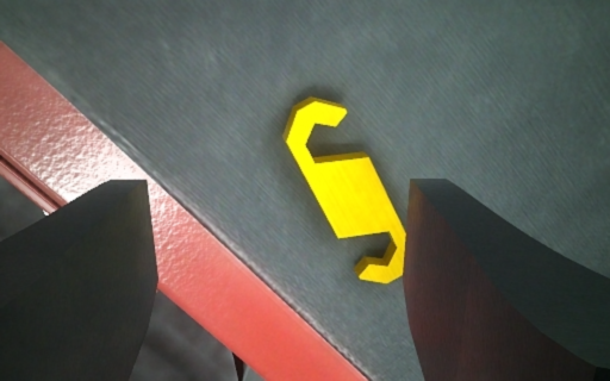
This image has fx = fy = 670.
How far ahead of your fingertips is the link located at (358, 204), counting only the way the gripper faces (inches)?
around 4.6 in
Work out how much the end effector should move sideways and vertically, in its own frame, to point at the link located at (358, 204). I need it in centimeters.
2.4 cm right / 5.6 cm down
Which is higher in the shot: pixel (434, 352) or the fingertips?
the fingertips
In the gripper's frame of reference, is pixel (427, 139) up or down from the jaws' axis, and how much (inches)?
1.5 in down
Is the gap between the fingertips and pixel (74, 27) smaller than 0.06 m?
nope
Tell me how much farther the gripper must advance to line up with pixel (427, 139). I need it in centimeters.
around 13.6 cm
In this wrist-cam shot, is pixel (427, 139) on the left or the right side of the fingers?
right
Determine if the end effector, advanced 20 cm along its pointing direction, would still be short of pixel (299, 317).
nope
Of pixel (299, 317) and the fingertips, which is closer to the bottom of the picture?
pixel (299, 317)
